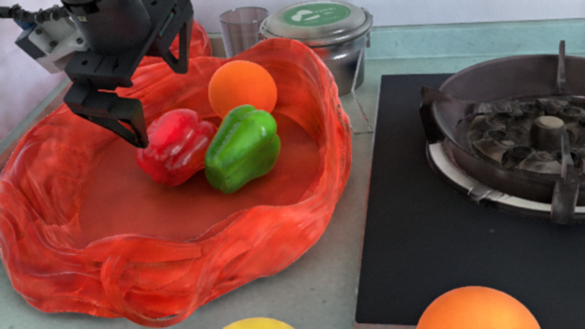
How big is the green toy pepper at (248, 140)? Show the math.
True span ≈ 9.0 cm
Edge pixels: (221, 191), (265, 110)
Apparent span = √((265 - 221)² + (191 - 110)²) = 92 px
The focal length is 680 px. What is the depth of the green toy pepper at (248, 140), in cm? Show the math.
Distance = focal length × true span / apparent span = 680 × 9.0 / 92 = 66.5 cm
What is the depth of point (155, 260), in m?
0.532
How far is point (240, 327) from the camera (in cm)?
41.5
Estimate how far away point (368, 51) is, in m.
0.928
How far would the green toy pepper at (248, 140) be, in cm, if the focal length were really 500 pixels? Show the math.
Distance = focal length × true span / apparent span = 500 × 9.0 / 92 = 48.9 cm
